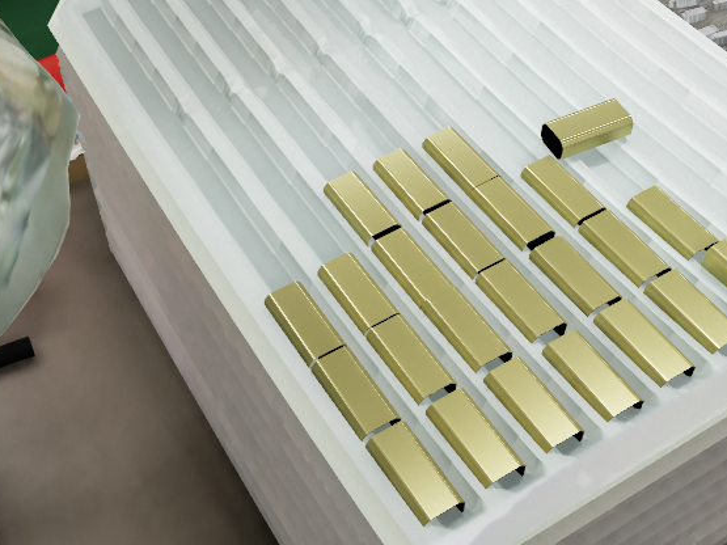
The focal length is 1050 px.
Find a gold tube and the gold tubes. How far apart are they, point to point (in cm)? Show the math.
Gold tube: at (477, 173), depth ≈ 50.2 cm
Gold tubes: at (577, 349), depth ≈ 43.0 cm
Difference in the image plane ≈ 7.6 cm
Depth difference = 50.2 − 43.0 = 7.2 cm
Straight-line distance = √(difference in the image plane² + depth difference²) = √(7.6² + 7.2²) = 10.5 cm
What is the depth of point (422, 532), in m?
0.385
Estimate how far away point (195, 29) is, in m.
0.588
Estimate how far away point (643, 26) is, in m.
0.586
